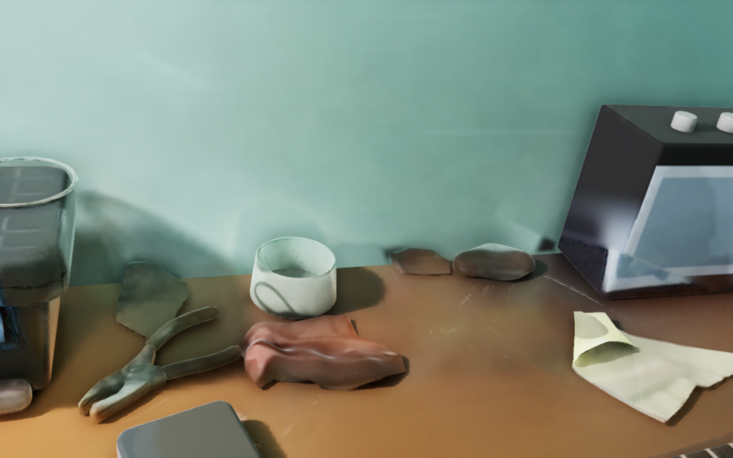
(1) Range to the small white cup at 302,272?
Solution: Estimated at 0.515 m.
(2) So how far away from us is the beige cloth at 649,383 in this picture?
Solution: It's roughly 0.453 m from the lens.
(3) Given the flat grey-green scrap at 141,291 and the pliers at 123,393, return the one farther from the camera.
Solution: The flat grey-green scrap, I'd say.
